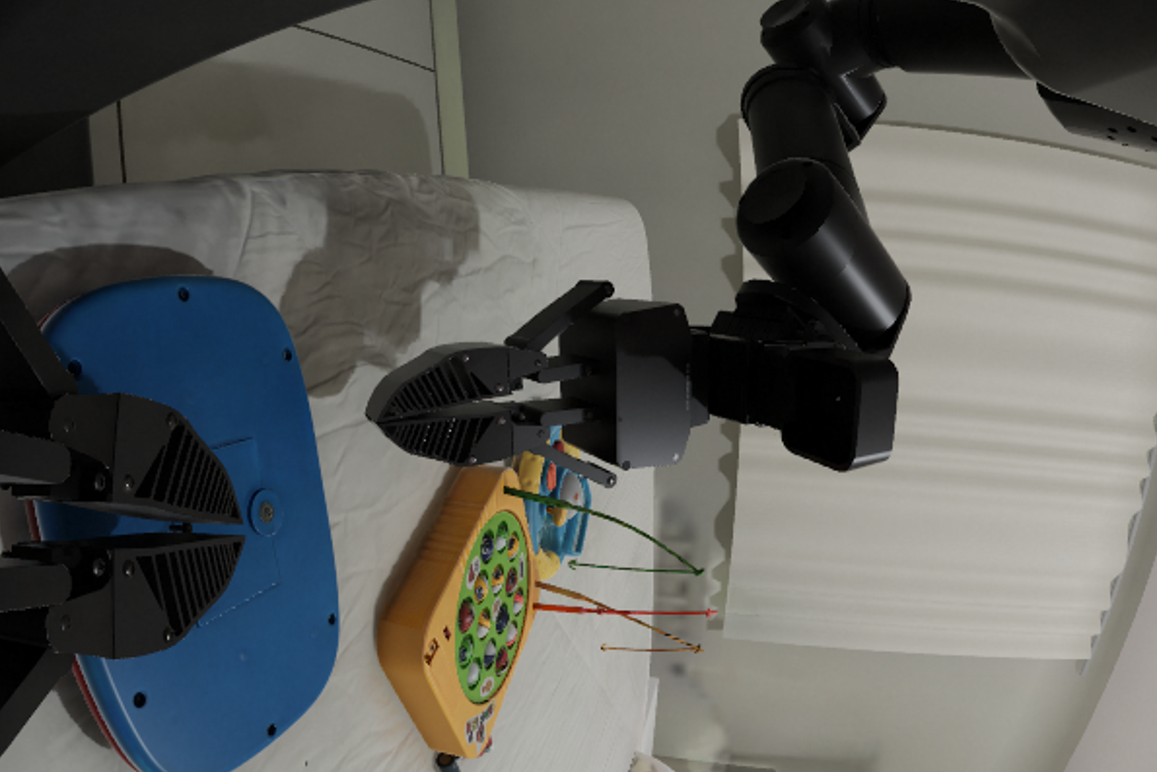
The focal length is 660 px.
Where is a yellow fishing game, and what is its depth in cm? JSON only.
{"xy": [446, 557], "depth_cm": 39.6}
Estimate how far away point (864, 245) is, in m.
0.345
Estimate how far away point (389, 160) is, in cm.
151.4
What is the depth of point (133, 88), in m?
0.297
